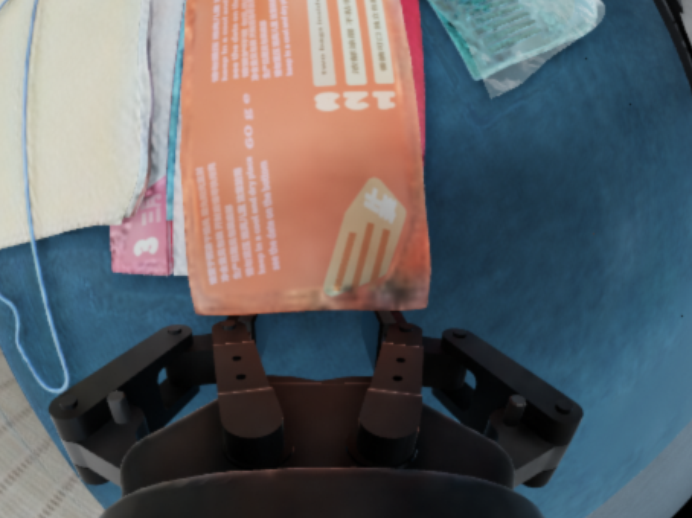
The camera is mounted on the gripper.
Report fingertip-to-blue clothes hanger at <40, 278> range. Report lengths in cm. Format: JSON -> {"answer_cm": 18.4}
